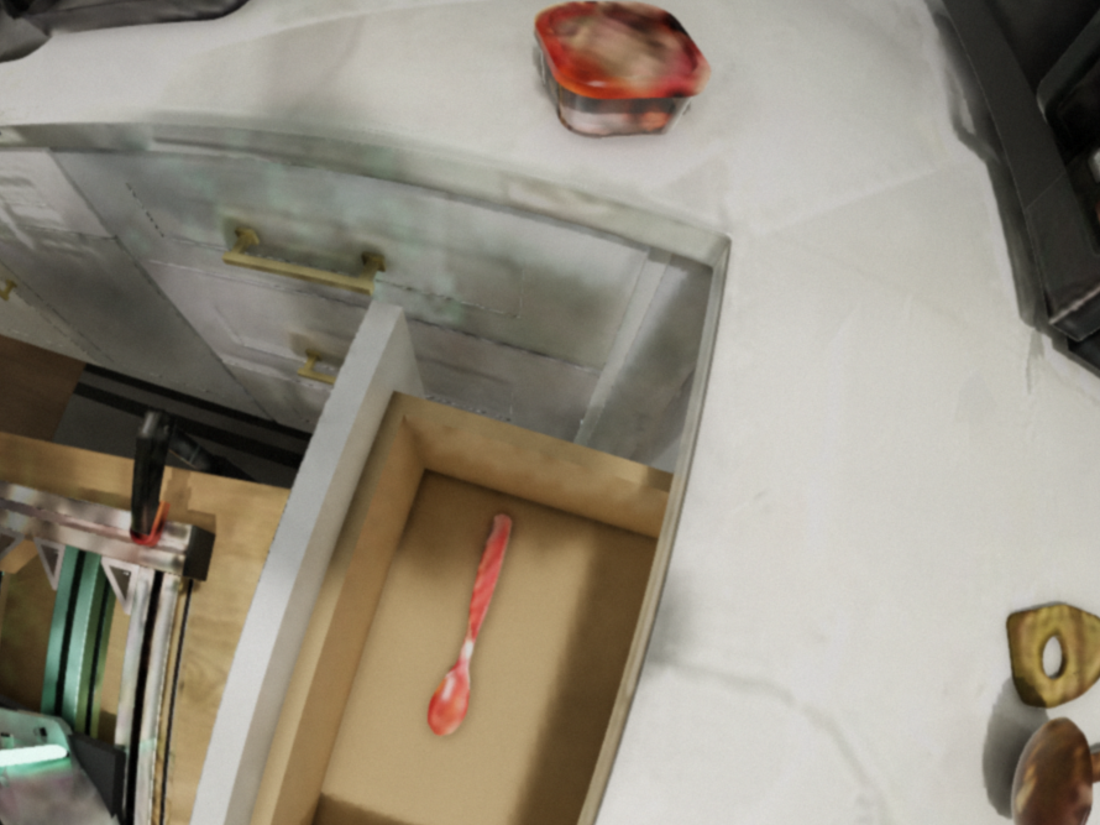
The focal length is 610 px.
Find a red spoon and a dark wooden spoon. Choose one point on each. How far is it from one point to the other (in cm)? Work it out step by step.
Red spoon: at (439, 715), depth ≈ 40.9 cm
Dark wooden spoon: at (1040, 798), depth ≈ 17.1 cm
Gap in the image plane ≈ 29.0 cm
Depth gap = 40.9 − 17.1 = 23.8 cm
Total distance = √(gap in the image plane² + depth gap²) = √(29.0² + 23.8²) = 37.5 cm
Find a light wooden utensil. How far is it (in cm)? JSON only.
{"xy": [1089, 632], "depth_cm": 23.7}
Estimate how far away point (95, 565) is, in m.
0.374
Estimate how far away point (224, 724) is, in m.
0.256
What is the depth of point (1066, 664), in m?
0.234
